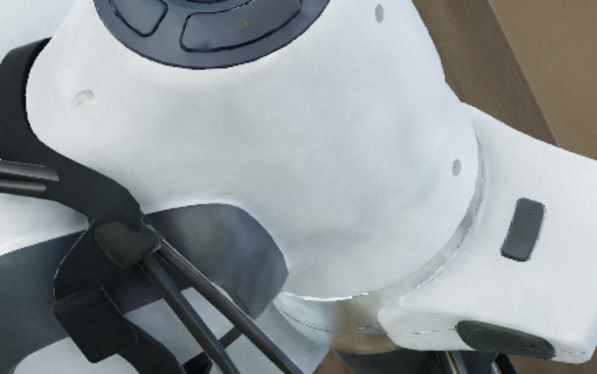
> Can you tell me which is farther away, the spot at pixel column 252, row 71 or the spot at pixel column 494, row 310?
The spot at pixel column 494, row 310
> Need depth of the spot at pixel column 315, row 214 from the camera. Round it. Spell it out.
Sixty centimetres
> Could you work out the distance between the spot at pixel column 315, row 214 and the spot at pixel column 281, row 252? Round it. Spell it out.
Two centimetres
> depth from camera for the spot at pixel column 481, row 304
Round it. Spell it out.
Sixty-five centimetres
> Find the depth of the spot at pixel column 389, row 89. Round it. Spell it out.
Fifty-eight centimetres
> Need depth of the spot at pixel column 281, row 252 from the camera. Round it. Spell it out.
Sixty-one centimetres
